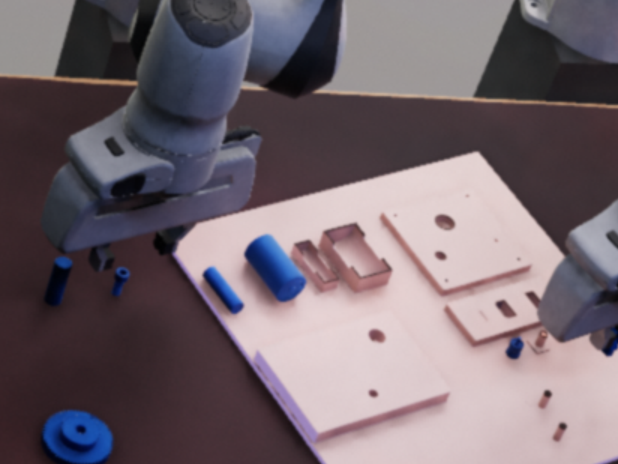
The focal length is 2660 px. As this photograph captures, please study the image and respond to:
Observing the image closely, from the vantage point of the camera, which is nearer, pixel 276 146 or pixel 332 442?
pixel 332 442

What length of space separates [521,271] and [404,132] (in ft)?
0.691

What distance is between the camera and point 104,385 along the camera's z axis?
2.349 meters

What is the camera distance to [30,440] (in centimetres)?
228.0

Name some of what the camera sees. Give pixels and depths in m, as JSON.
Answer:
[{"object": "blue large cylinder", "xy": [287, 277], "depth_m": 2.454}, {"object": "blue thin rod", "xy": [213, 272], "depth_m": 2.455}, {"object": "blue medium cylinder", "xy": [57, 277], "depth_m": 2.374}]

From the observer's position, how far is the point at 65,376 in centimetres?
234.4

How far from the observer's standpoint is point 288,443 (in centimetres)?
236.0

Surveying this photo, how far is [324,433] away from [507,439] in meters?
0.182

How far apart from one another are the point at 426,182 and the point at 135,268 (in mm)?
344

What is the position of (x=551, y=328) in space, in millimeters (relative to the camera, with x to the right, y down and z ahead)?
(216, 86, 2385)

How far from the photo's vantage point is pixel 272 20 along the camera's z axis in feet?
7.451

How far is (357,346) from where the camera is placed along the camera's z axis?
244.1 cm

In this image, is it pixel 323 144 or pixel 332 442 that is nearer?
pixel 332 442

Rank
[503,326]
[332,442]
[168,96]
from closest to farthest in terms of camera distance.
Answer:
1. [168,96]
2. [332,442]
3. [503,326]

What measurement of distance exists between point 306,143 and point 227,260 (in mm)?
209

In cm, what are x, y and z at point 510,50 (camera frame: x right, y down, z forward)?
(22.5, -20.3, 298.1)

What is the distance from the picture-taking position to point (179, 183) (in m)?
2.272

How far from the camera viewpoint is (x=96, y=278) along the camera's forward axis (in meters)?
2.439
